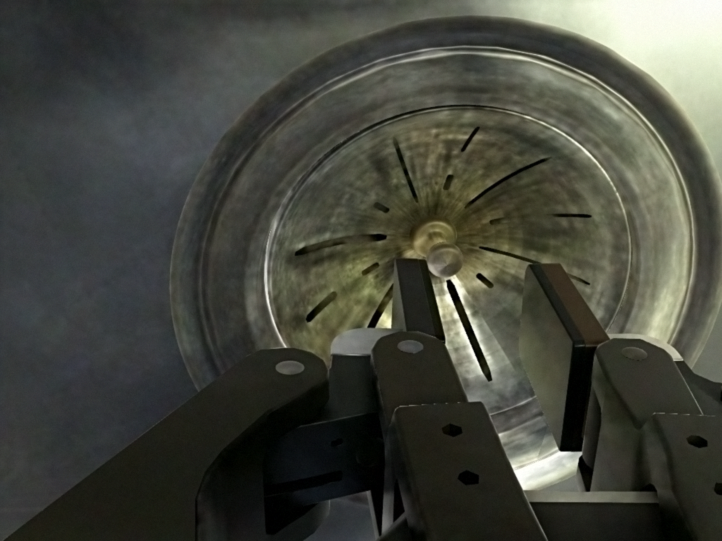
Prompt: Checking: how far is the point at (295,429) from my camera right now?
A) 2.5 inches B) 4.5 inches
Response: B

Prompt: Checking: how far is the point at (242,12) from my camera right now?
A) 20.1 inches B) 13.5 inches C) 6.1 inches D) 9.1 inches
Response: C

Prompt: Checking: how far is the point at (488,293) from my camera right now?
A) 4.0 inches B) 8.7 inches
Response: B

